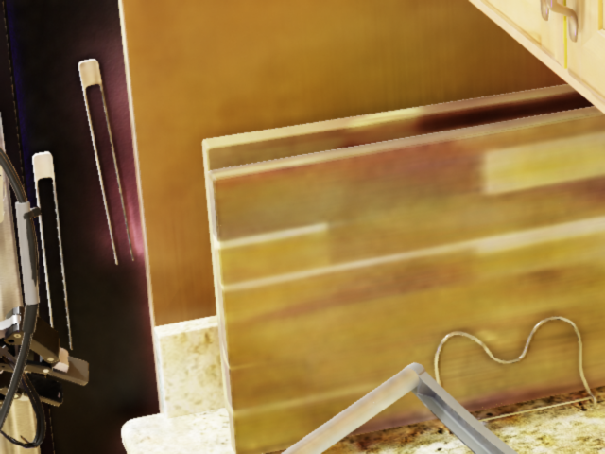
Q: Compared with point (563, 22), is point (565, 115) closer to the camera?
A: nope
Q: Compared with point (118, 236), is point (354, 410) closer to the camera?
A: yep
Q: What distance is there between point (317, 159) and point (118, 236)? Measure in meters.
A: around 0.27 metres
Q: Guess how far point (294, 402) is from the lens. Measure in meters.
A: around 2.21 metres
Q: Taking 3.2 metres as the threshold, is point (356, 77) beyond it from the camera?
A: nope
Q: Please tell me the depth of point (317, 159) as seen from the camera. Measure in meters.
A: around 2.12 metres
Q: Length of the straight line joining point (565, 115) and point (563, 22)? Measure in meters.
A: around 0.40 metres
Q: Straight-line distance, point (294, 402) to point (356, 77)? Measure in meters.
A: around 0.35 metres
